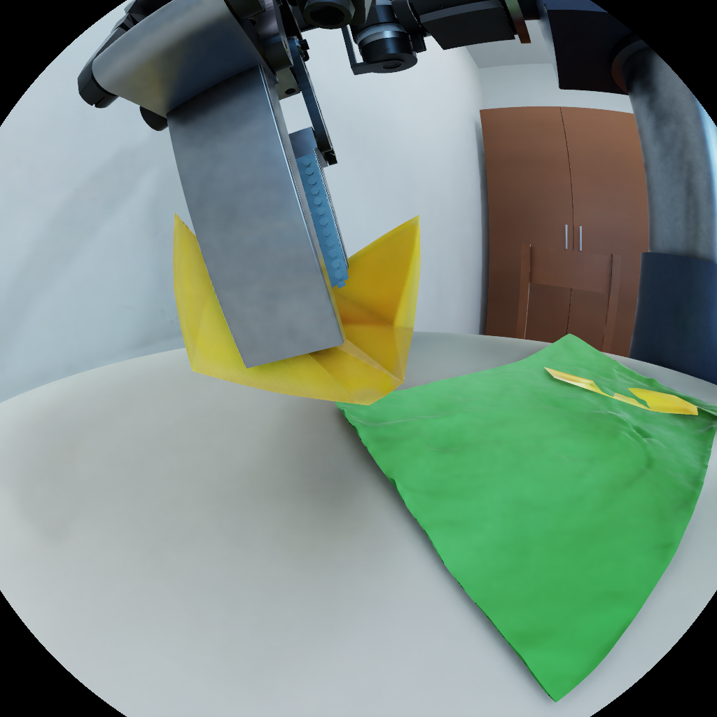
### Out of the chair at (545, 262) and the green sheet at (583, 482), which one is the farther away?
chair

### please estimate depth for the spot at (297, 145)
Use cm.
9.0

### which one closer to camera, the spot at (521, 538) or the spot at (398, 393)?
spot at (521, 538)

